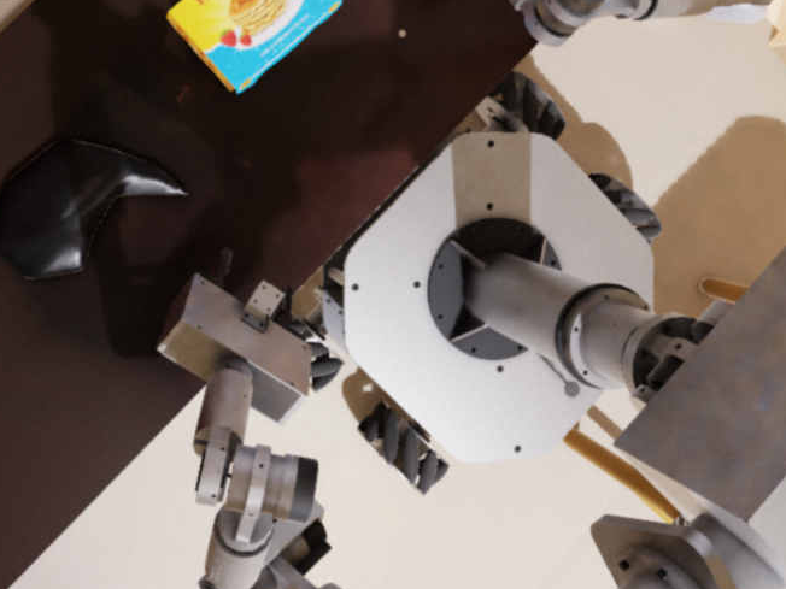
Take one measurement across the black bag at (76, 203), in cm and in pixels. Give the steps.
Physical size ≈ 11.6 cm
Edges: (40, 153), (96, 231)
Apparent size = sqrt((96 - 40)^2 + (231 - 153)^2) = 96 px
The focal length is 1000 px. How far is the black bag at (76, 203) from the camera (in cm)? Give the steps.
Distance = focal length * physical size / apparent size = 1000 * 11.6 / 96 = 120.8 cm
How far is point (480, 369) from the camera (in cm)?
176.0
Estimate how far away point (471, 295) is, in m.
1.692
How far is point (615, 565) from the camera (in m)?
0.948
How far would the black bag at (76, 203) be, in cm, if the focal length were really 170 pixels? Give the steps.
Distance = focal length * physical size / apparent size = 170 * 11.6 / 96 = 20.5 cm
